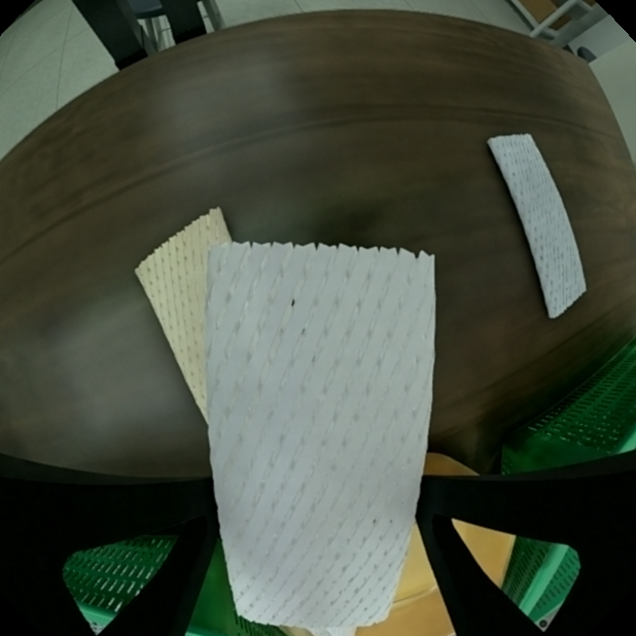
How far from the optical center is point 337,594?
2.53 inches

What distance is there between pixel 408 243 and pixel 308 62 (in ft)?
0.460

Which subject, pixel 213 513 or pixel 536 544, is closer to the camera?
pixel 213 513

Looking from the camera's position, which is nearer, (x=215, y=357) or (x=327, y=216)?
(x=215, y=357)

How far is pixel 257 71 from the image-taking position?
136mm

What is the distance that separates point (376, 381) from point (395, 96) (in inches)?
7.31

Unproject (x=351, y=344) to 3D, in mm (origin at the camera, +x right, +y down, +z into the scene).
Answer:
(8, 6, 66)

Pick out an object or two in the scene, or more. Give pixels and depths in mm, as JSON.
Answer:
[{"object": "white foam net", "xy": [276, 514], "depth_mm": 64}]

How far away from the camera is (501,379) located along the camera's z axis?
0.178m

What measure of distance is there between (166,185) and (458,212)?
0.179 metres

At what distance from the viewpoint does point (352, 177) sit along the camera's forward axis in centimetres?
15.1

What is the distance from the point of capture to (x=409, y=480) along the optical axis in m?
0.067

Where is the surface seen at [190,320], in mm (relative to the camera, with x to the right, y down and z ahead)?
(-65, 1, 139)

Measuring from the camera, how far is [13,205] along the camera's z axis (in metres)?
0.120

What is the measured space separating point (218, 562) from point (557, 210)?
0.350 metres

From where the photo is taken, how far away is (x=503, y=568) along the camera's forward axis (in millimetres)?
125

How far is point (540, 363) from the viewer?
0.183 m
